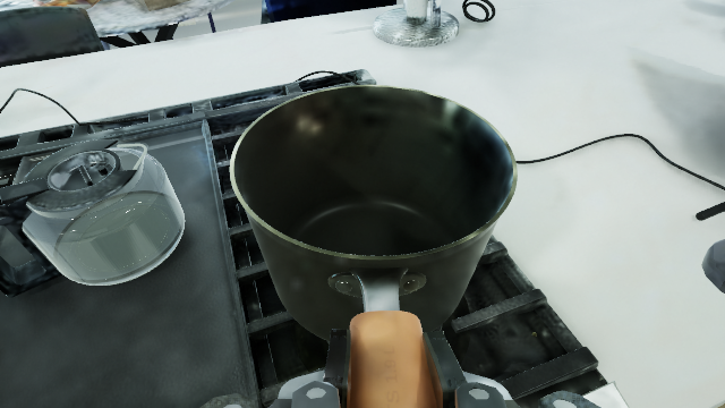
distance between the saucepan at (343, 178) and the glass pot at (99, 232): 8.1 in
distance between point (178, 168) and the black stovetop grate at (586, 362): 18.7 in
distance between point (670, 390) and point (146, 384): 16.4 in
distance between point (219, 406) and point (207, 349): 10.7 in
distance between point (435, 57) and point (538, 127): 10.5 in
